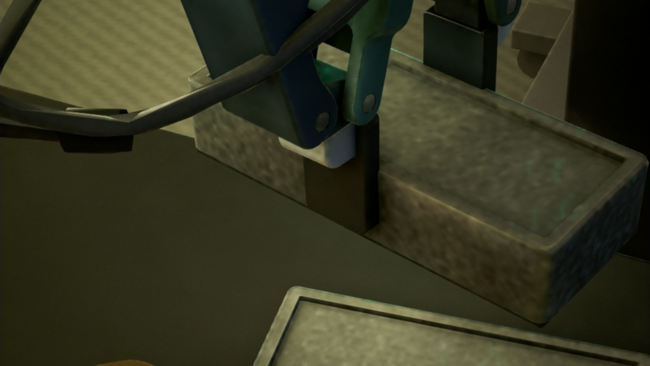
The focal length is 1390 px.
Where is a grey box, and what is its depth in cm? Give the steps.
Position in the image: (475, 155)
Endpoints: (453, 283), (528, 105)
Size in pixels = sqrt((528 - 453)^2 + (283 - 105)^2) = 193 px
Actual size: about 5.5 cm
Distance = focal length * actual size / size in pixels = 1390 * 5.5 / 193 = 39.6 cm
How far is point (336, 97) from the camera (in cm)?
34.1
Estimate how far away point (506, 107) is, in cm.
38.5
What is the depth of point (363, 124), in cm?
34.6
